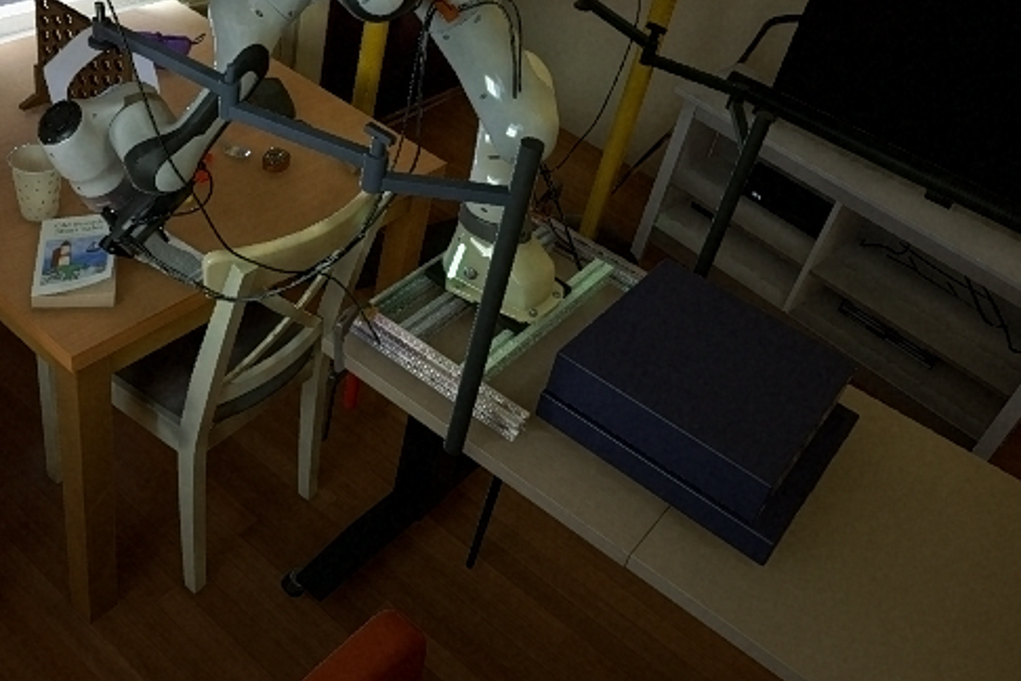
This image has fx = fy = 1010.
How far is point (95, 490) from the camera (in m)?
1.746
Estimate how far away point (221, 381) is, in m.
1.706
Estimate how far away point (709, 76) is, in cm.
194.2
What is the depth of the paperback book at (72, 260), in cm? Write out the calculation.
Actual span ~ 13.5 cm
Edges: (35, 260), (117, 260)
Apparent span = 117 - 35 = 82 px
Depth = focal length * actual span / apparent span = 1010 * 13.5 / 82 = 166.3 cm
